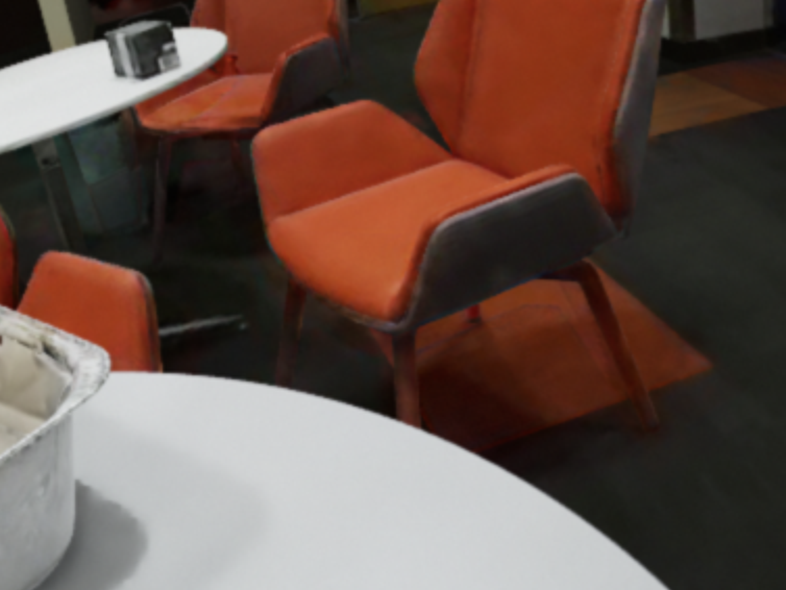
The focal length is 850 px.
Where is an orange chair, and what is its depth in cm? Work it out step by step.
Pixel: (370, 203)
Edge pixels: (256, 185), (637, 194)
Apparent size = √((637 − 256)² + (194 − 185)²) = 381 px
Physical size ≈ 67.0 cm
Distance = focal length × physical size ÷ apparent size = 850 × 67.0 ÷ 381 = 149.5 cm
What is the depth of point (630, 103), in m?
1.20
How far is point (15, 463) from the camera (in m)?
0.38
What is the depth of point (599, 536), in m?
0.40
